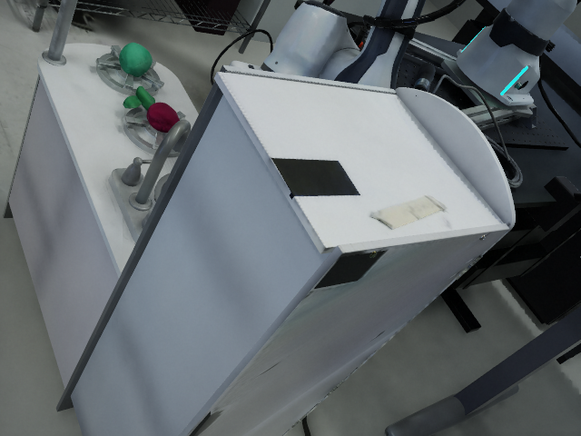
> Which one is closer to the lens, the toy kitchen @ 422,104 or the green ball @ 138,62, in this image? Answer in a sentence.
Checking the toy kitchen @ 422,104 against the green ball @ 138,62, the one with less depth is the toy kitchen.
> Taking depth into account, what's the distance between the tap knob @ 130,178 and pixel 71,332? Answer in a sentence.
A string stretched from the tap knob @ 130,178 to pixel 71,332 would measure 323 mm.
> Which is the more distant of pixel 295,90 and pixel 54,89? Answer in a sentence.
Between pixel 295,90 and pixel 54,89, the more distant from the lens is pixel 54,89.
